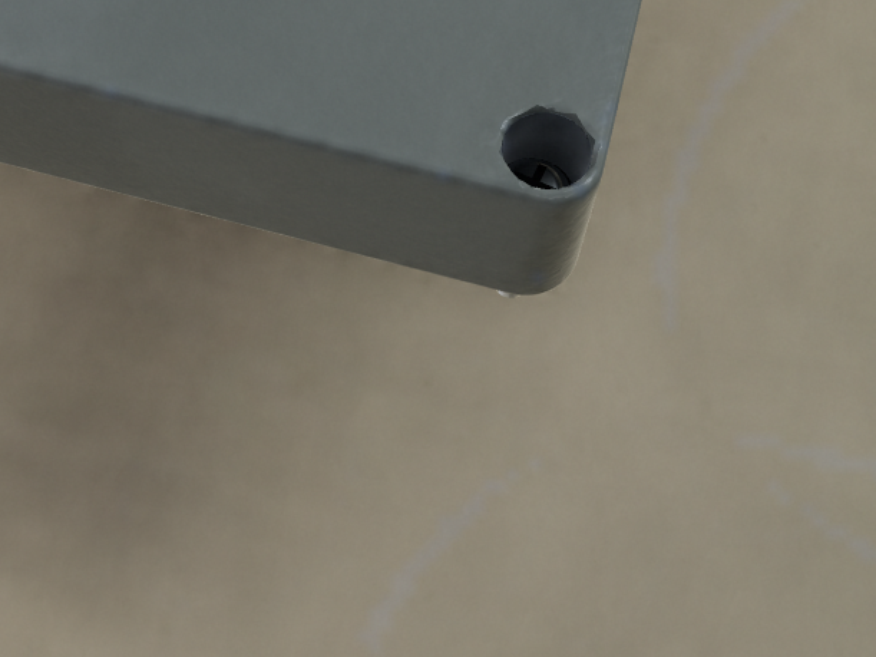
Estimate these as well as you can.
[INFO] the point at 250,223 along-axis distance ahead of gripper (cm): 4
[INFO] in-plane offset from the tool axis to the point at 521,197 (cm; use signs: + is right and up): 1, 0
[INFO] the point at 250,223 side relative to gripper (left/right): left
